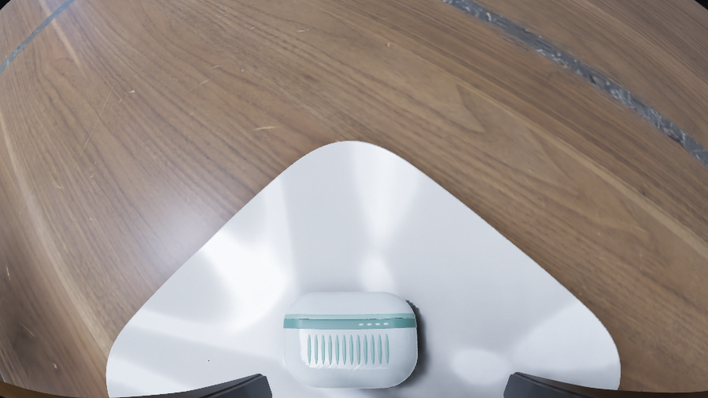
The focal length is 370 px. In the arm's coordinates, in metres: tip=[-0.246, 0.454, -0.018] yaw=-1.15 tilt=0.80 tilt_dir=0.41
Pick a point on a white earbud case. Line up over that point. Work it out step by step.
White earbud case: pixel (323, 342)
Where the gripper would land: (386, 375)
Gap right in the picture ~ -0.027 m
Gap up in the picture ~ 0.014 m
Picture right, in the arm's axes = (cos(yaw), sin(yaw)) = (cos(-1.15), sin(-1.15)) = (0.408, -0.913)
Picture up, in the arm's axes = (-sin(yaw), cos(yaw)) = (0.913, 0.408)
Move = gap right * picture right + gap up * picture up = -0.027 * (0.408, -0.913) + 0.014 * (0.913, 0.408) = (0.002, 0.030) m
Target = tip + move = (-0.246, 0.454) + (0.002, 0.030) = (-0.244, 0.484) m
Distance to move = sqrt(0.002**2 + 0.030**2) = 0.030 m
Lined up before the move (within 0.02 m)? 0.030 >= 0.02, so no
